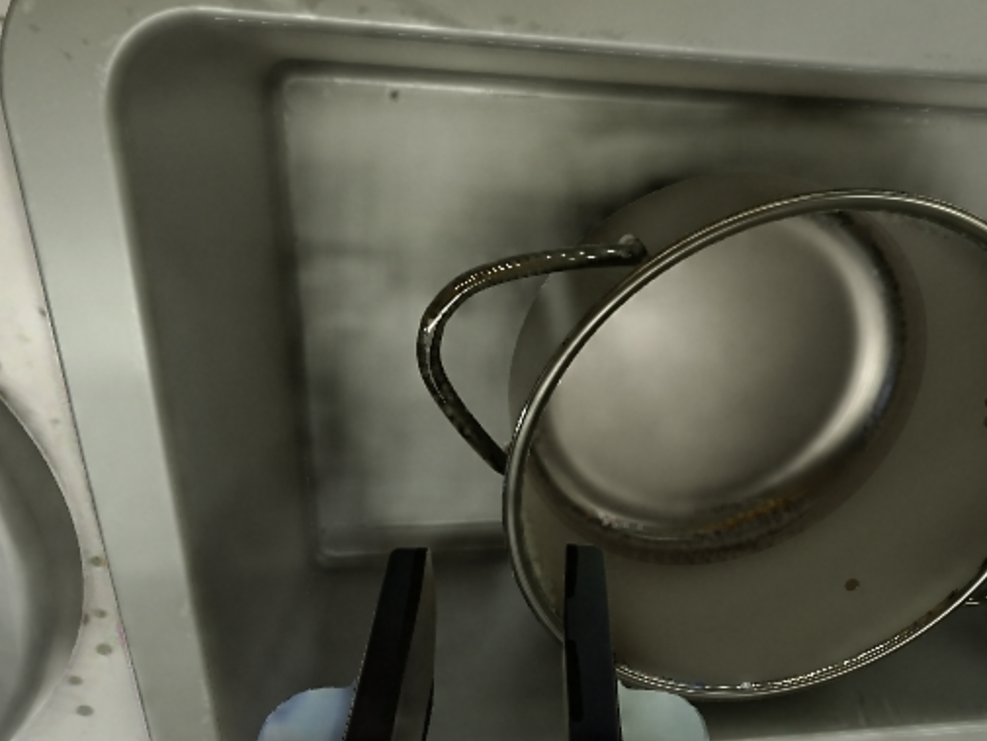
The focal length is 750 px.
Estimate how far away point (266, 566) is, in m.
0.186
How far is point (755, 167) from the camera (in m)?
0.195
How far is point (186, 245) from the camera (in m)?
0.133
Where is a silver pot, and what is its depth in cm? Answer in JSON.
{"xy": [845, 493], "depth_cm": 23.0}
